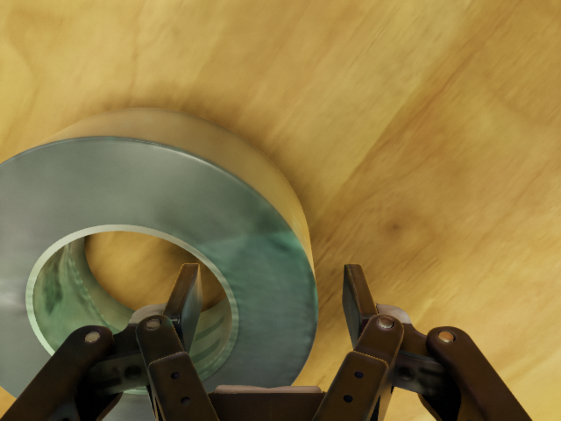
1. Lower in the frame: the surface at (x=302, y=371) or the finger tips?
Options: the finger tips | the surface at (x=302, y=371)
the surface at (x=302, y=371)
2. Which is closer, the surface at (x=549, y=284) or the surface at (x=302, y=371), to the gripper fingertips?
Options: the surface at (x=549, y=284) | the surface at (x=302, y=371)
the surface at (x=302, y=371)
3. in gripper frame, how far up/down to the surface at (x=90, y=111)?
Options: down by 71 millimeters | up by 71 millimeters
up by 71 millimeters
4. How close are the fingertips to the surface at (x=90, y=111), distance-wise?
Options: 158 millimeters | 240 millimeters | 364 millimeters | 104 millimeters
104 millimeters
